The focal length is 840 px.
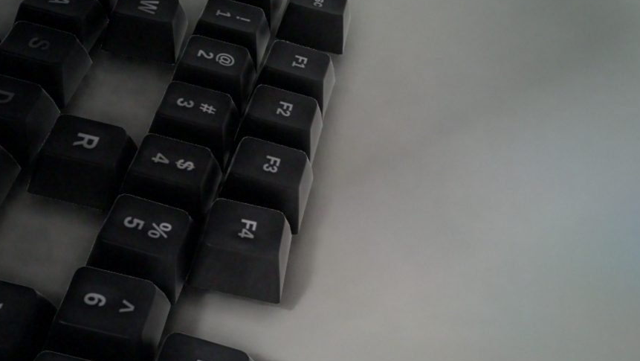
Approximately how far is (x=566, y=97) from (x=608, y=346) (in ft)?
0.274

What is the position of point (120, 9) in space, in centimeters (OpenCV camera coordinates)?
(-4.8, -4.1, 19.9)

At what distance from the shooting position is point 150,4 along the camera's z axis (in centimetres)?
20.3

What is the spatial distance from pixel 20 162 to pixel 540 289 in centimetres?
11.3

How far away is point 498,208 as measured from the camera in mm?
198

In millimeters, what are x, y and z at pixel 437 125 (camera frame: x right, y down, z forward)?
(30, -14, 215)

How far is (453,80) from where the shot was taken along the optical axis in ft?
0.755

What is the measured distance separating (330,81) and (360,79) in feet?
0.067

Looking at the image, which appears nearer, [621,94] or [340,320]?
[340,320]

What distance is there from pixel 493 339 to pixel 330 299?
0.112ft

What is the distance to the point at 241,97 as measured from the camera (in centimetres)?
19.3

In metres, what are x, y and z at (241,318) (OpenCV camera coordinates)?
(-0.015, 0.027, 0.162)

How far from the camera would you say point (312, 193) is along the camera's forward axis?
189 mm

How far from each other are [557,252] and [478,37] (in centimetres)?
8.1

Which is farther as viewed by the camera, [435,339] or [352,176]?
[352,176]

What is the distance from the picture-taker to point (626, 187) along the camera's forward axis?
0.700 feet

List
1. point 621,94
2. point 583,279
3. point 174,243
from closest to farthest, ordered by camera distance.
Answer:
point 174,243
point 583,279
point 621,94

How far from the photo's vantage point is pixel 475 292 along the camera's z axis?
0.178m

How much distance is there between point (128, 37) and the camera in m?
0.199

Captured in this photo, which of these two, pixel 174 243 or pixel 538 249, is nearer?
pixel 174 243

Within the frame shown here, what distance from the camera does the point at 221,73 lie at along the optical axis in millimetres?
189

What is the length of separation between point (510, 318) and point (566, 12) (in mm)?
130

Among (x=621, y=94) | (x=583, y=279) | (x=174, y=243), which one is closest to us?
(x=174, y=243)
